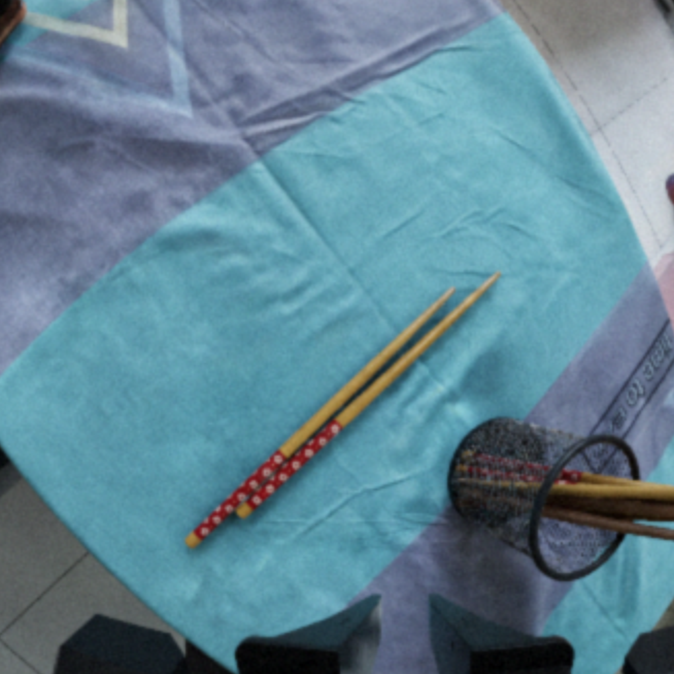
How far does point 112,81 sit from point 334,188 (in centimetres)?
16.4

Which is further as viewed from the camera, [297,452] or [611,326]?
[611,326]

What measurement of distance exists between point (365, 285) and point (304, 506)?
5.70 inches

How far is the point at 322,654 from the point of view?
3.91 inches

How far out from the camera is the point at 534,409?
1.064 feet

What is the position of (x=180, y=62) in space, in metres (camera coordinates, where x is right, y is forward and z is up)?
(-0.107, 0.250, 0.174)

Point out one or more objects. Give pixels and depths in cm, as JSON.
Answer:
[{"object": "red floral chopstick", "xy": [227, 510], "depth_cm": 25.7}, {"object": "black mesh cup", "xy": [489, 425], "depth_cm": 31.1}]

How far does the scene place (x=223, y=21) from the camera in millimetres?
254

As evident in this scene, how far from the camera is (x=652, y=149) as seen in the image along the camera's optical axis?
1.381 m

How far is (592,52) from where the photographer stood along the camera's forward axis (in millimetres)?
1295

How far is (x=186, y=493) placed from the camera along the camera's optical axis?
259mm

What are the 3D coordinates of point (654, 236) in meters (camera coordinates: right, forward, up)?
(1.152, 1.371, 0.377)

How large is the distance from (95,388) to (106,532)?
0.294 ft

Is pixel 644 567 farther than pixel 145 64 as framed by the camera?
Yes

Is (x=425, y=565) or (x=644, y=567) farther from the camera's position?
(x=644, y=567)

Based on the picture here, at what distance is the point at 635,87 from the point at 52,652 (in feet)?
8.836

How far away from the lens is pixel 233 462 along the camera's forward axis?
0.266m

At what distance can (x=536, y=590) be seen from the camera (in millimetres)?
324
